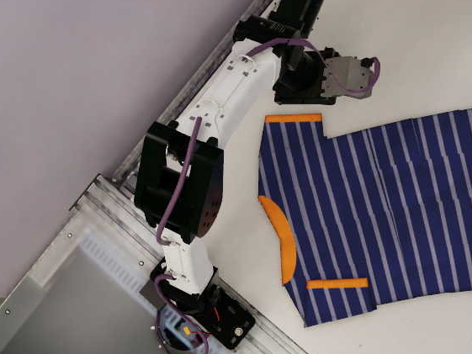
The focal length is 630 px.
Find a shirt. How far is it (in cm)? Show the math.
Location: (347, 223)
Edges: (364, 129), (370, 311)
Size in the image = √((370 − 364)² + (311 − 129)²) = 182 px
Real size ≈ 31.4 cm
Depth = focal length × real size / size in the image = 630 × 31.4 / 182 = 108.7 cm
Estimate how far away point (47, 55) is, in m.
0.858
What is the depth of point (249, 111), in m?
1.157
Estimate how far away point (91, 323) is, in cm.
115.5
